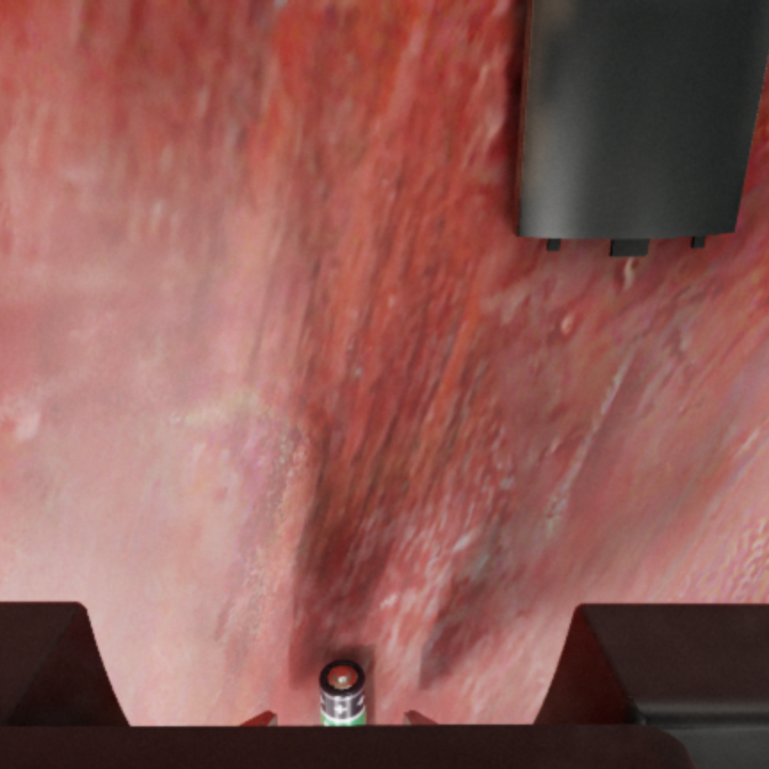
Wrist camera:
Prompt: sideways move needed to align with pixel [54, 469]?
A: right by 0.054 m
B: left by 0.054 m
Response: B

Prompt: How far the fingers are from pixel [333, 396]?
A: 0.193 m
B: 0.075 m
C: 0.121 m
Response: B

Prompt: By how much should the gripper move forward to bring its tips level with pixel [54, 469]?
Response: 0.010 m

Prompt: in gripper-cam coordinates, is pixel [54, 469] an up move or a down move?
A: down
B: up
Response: B

